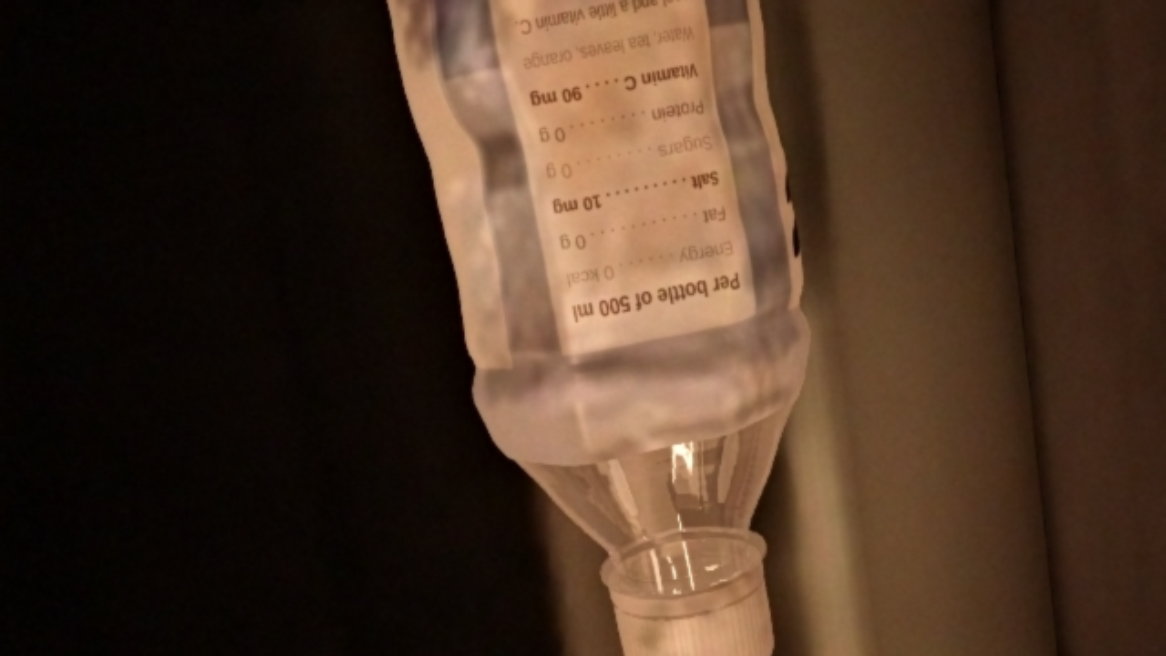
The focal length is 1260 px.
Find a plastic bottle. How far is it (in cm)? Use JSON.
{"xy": [653, 232], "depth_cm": 20.3}
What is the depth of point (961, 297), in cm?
26.6
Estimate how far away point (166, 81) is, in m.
0.266
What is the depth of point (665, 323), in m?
0.205
